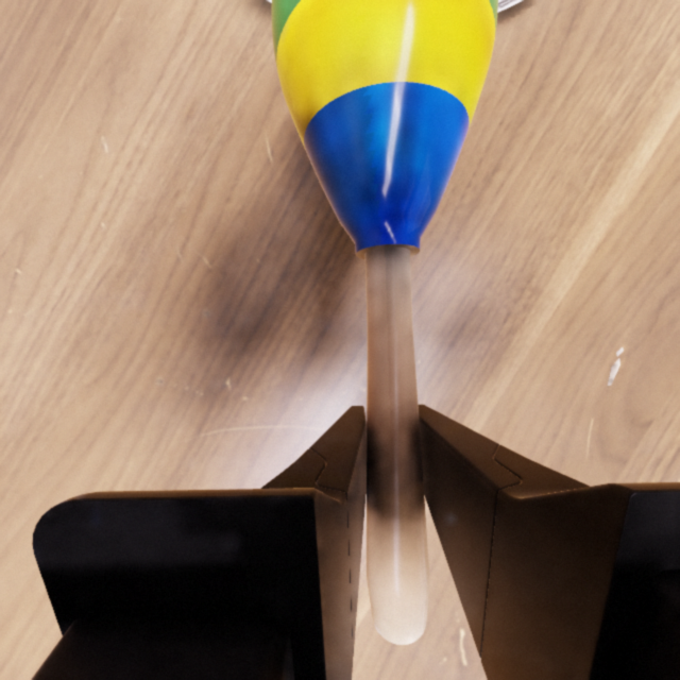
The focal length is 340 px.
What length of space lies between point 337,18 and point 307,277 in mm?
120

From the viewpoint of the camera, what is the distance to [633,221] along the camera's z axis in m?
0.180

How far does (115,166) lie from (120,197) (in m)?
0.017

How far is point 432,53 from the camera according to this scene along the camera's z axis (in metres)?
0.068

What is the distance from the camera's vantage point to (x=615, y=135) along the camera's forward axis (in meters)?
0.179

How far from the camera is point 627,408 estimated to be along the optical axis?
0.183 meters

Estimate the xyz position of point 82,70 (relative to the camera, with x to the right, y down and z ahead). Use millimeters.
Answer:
(-138, -145, 181)

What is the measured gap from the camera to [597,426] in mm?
183

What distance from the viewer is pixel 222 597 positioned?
0.115 feet

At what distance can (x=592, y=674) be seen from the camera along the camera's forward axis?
37 mm

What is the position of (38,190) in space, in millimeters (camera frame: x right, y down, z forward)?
(-163, -81, 183)

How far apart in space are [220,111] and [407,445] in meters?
0.195

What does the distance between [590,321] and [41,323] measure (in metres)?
0.299

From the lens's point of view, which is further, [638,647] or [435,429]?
[435,429]

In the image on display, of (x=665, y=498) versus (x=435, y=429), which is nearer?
(x=665, y=498)

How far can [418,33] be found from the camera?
66 mm

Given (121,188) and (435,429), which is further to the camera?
(121,188)
